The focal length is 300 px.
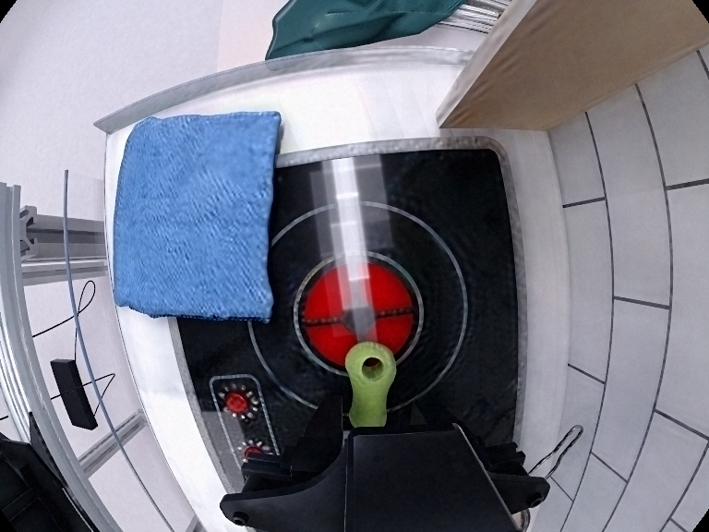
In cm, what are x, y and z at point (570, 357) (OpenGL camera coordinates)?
(13.5, -5.7, -14.5)

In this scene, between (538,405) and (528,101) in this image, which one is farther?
(538,405)

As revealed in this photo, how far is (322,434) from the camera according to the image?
3.59 inches

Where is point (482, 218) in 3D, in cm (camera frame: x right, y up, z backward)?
(6.3, 2.4, -13.6)

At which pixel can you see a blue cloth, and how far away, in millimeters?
(168,254), 125 millimeters

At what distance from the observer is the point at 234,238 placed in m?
0.126

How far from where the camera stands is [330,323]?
13.7 cm

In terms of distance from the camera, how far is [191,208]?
0.125 metres

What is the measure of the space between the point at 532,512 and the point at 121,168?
38.8 centimetres

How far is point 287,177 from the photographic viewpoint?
13.3cm

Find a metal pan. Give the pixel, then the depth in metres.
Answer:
(553,453), 0.115 metres

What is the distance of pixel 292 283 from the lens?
0.135 meters

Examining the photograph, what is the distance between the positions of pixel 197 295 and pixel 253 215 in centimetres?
4.7

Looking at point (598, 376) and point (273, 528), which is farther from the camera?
point (598, 376)

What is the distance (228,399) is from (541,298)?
179 millimetres

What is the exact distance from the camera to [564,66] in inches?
2.76

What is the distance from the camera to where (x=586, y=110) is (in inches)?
4.00

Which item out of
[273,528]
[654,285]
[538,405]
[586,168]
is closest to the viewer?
[273,528]

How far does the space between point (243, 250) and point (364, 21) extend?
0.698 m
